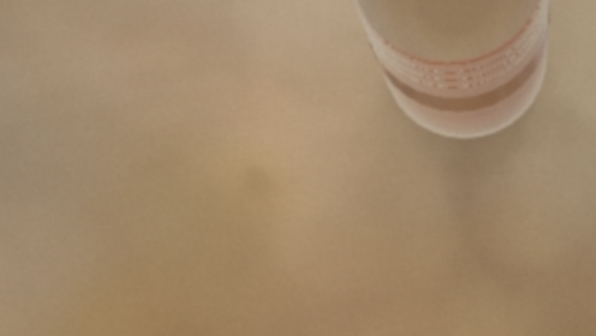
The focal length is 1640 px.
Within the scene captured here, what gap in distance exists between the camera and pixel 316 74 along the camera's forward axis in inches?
22.37

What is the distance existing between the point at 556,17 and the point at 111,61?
15.6 cm

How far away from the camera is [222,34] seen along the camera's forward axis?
575 millimetres

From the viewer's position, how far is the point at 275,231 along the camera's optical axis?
1.843 ft

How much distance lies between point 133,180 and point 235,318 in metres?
0.060

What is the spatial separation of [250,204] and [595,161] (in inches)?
4.66

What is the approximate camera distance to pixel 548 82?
556 millimetres

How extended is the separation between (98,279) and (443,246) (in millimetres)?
119

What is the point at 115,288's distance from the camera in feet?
1.858

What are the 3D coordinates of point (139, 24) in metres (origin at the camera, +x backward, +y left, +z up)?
(-0.580, 0.056, 0.050)

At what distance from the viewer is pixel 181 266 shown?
0.564 metres

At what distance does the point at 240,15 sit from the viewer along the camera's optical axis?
1.888ft

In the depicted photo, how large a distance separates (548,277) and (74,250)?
163 millimetres

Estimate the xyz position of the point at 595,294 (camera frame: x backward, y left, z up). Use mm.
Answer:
(-543, -99, -42)

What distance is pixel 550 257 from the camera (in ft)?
1.795

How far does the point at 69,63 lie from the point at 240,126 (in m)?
0.066

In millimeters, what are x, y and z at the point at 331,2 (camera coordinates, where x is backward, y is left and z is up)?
(-572, -12, 58)

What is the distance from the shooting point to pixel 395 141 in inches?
22.08
